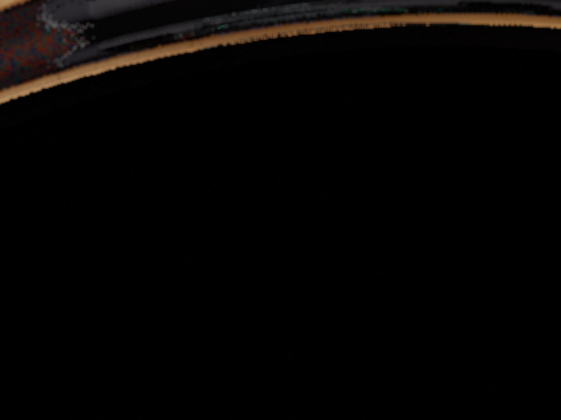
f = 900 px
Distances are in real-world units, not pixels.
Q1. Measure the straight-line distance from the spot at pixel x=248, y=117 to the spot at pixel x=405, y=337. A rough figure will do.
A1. 4 cm.

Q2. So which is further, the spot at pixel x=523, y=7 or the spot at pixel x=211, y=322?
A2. The spot at pixel x=211, y=322.

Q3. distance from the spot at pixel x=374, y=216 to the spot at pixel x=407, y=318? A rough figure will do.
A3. 2 cm.

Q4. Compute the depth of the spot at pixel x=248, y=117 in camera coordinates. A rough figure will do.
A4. 14 cm.

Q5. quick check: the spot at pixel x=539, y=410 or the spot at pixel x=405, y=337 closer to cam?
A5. The spot at pixel x=539, y=410.

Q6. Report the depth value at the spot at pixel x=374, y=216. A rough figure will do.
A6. 14 cm.

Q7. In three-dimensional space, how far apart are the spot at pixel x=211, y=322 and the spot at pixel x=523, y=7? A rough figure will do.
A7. 12 cm.

